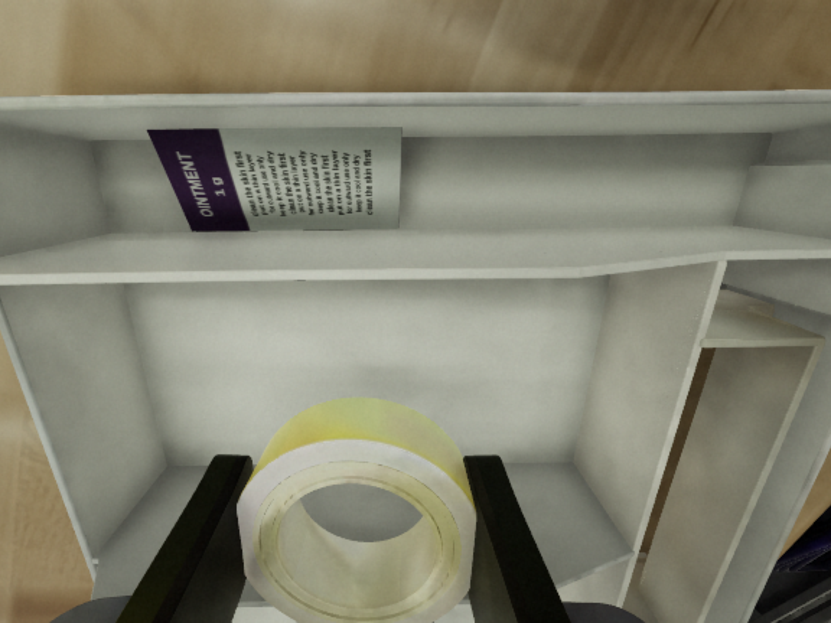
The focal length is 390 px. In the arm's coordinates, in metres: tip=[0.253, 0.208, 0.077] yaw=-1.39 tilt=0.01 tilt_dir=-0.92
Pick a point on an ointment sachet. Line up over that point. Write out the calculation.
Ointment sachet: pixel (364, 160)
Spot straight below the gripper: (367, 363)
Gap right in the image ≈ 0.001 m
Gap up in the image ≈ 0.065 m
Image right, in the arm's axes = (cos(yaw), sin(yaw)) = (cos(-1.39), sin(-1.39)) = (0.180, -0.984)
Image up, in the arm's axes = (-sin(yaw), cos(yaw)) = (0.984, 0.180)
Move = gap right * image right + gap up * image up = 0.001 * (0.180, -0.984) + 0.065 * (0.984, 0.180) = (0.064, 0.011) m
Target = tip + move = (0.253, 0.208) + (0.064, 0.011) = (0.317, 0.219) m
Distance to move = sqrt(0.064^2 + 0.011^2) = 0.065 m
Lined up already (within 0.02 m)? 0.065 >= 0.02, so no
